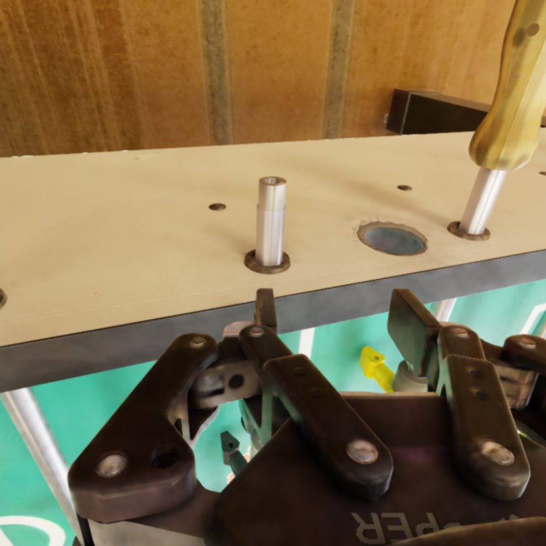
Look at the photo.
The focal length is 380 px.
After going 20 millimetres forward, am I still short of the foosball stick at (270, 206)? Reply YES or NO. YES
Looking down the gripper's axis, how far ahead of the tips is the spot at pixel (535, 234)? 103 millimetres from the fingertips.
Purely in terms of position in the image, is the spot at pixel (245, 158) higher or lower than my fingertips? The spot at pixel (245, 158) is higher in the image.
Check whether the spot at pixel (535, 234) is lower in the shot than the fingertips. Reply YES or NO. NO.
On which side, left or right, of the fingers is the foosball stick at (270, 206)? The answer is left.
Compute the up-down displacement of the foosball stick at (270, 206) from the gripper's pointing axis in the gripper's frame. 36 millimetres up in the wrist view.
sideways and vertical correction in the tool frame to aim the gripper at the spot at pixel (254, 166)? Move the gripper 36 millimetres to the left and 38 millimetres up.
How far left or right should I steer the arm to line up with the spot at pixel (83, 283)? It's 124 millimetres to the left.
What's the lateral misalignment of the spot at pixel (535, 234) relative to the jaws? Probably 162 millimetres to the right.
